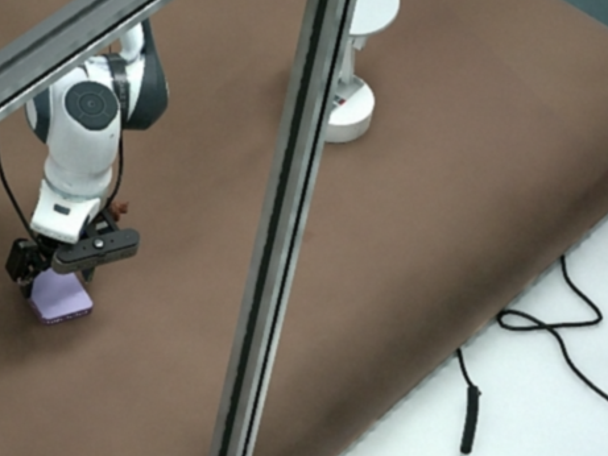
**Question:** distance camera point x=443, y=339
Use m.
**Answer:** 4.49 m

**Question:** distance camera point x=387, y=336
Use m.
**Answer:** 4.47 m

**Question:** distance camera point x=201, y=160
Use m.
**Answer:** 4.66 m

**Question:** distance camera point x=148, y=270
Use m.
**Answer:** 4.50 m

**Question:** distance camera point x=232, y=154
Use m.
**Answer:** 4.68 m

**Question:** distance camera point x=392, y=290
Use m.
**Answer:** 4.54 m

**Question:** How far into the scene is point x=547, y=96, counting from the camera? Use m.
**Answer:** 4.87 m

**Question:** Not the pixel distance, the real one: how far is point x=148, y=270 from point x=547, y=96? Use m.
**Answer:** 0.73 m

